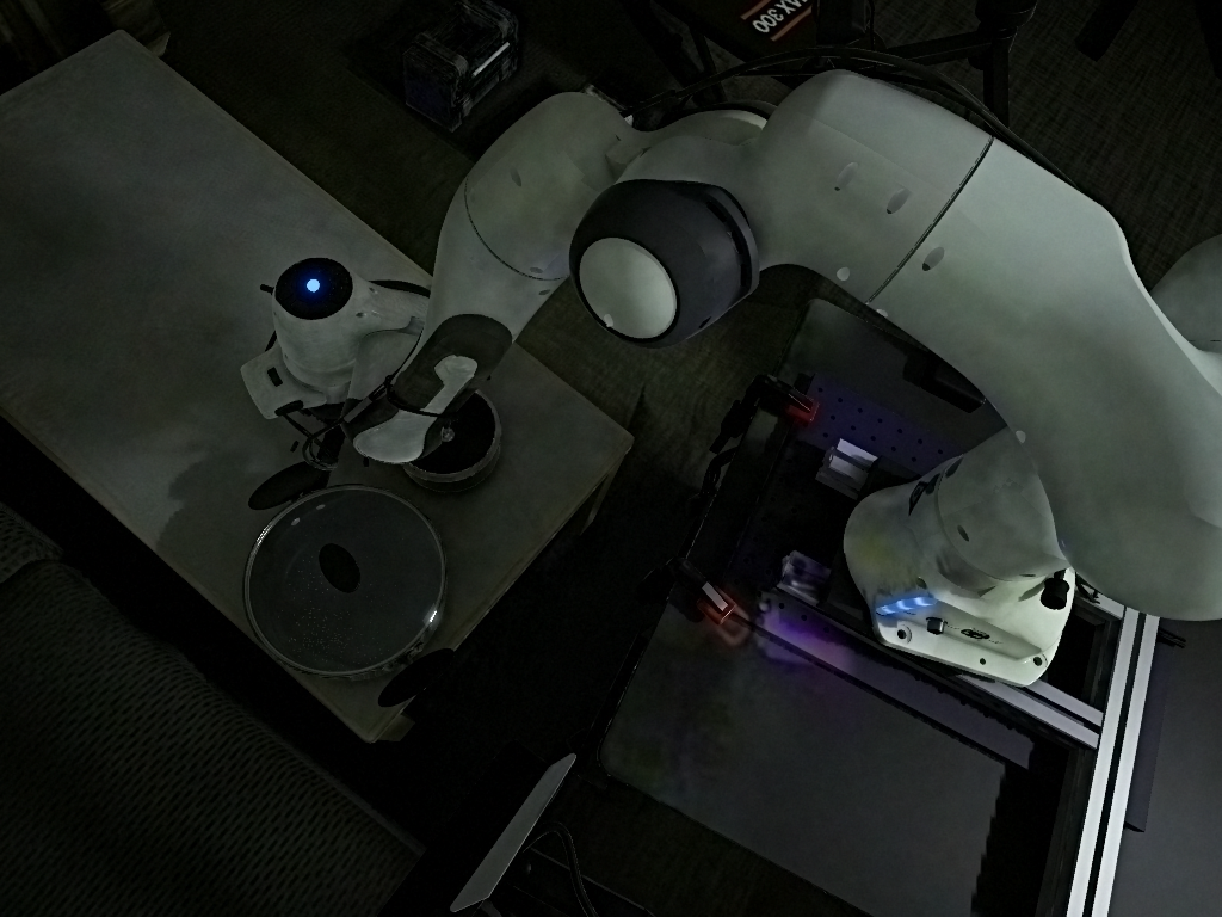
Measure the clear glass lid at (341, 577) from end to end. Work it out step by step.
Actual span ~ 23.1 cm
Opposite edges: (277, 513), (411, 648)
Span in the image = sqrt((411 - 277)**2 + (648 - 513)**2) = 190 px
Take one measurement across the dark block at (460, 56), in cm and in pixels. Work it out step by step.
Actual span ~ 32.7 cm
Opposite edges: (411, 107), (507, 10)
Span in the image = sqrt((507 - 411)**2 + (107 - 10)**2) = 136 px
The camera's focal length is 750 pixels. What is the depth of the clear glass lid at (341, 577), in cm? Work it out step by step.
Depth = focal length * actual span / span in the image = 750 * 23.1 / 190 = 91.2 cm
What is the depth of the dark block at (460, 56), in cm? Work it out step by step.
Depth = focal length * actual span / span in the image = 750 * 32.7 / 136 = 180.3 cm
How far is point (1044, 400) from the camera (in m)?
0.400
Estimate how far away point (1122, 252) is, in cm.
38.3
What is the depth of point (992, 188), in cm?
38.6
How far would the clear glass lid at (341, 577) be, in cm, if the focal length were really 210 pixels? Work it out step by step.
Depth = focal length * actual span / span in the image = 210 * 23.1 / 190 = 25.5 cm
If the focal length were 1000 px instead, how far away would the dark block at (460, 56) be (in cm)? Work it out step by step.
Depth = focal length * actual span / span in the image = 1000 * 32.7 / 136 = 240.4 cm
